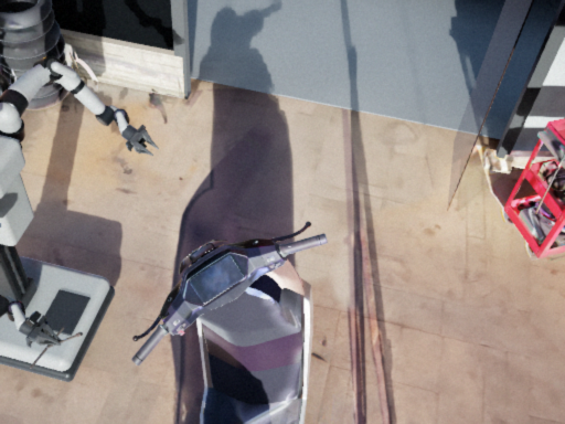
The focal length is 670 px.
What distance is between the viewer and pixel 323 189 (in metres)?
3.759

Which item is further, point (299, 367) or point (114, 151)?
point (114, 151)

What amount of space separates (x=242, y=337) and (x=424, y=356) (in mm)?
1163

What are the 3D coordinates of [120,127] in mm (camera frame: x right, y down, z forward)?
(-618, -323, 2545)

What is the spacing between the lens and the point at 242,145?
394.1 cm

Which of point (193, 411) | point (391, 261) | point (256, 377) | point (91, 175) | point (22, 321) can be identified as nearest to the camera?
point (22, 321)

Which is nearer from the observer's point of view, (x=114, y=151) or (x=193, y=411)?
(x=193, y=411)

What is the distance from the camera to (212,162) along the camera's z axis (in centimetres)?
383.1

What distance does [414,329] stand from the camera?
3.215 metres

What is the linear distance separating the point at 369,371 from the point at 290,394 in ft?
2.073

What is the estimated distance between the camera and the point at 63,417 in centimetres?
281.4

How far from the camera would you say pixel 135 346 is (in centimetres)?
305.1

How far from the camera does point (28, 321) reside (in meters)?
2.186

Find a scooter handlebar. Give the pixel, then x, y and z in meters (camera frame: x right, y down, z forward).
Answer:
(230,263), at (-0.164, 0.160, 2.078)

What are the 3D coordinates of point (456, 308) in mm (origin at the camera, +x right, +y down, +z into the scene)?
(864, 480, 3308)

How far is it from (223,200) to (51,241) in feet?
3.013

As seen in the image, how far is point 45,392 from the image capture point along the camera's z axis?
2880mm

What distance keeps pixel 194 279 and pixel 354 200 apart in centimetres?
179.9
